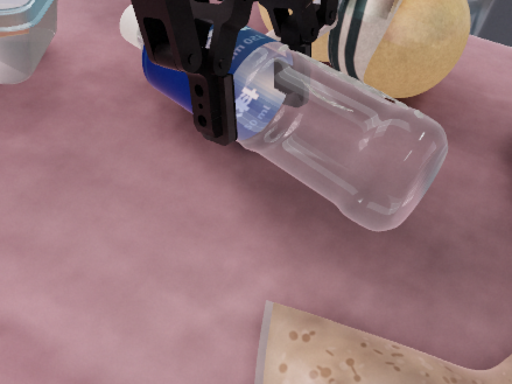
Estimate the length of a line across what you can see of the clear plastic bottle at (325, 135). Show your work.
True span ≈ 10.3 cm
Opposite edges: (234, 90), (429, 187)
Span in pixels = √((429 − 234)² + (187 − 90)²) = 218 px
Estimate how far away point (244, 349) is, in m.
0.168
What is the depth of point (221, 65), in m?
0.205
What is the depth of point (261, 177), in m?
0.248
